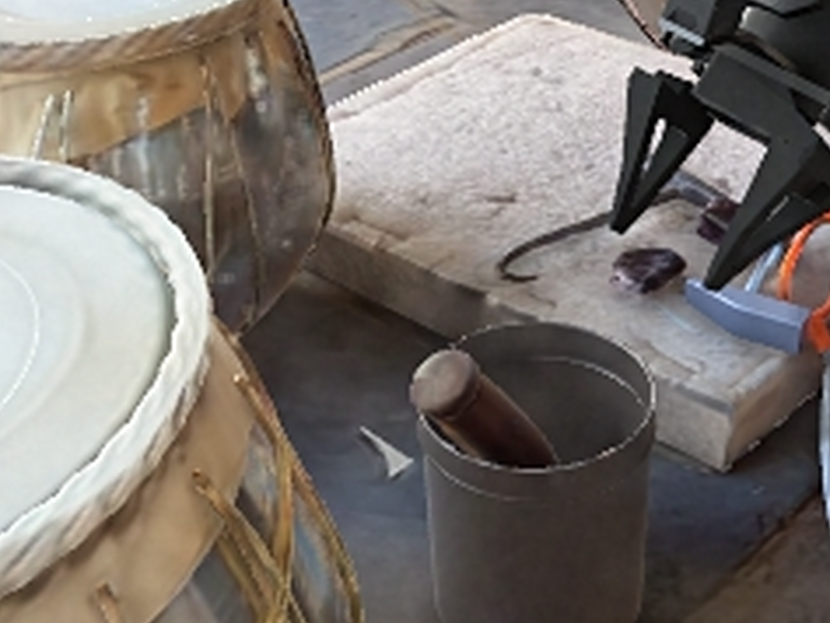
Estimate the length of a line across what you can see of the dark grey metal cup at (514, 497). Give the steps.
Physical size: about 11.2 cm
Edges: (428, 497), (647, 497)
Size in pixels = 647 - 428 = 219 px
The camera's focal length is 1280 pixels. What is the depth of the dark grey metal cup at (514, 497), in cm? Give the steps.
Distance from the camera = focal length * physical size / size in pixels = 1280 * 11.2 / 219 = 65.5 cm
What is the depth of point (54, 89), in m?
0.720
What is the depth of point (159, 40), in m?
0.718
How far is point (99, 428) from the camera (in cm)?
39.4
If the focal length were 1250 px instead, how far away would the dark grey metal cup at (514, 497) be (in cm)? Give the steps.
Distance from the camera = focal length * physical size / size in pixels = 1250 * 11.2 / 219 = 63.9 cm
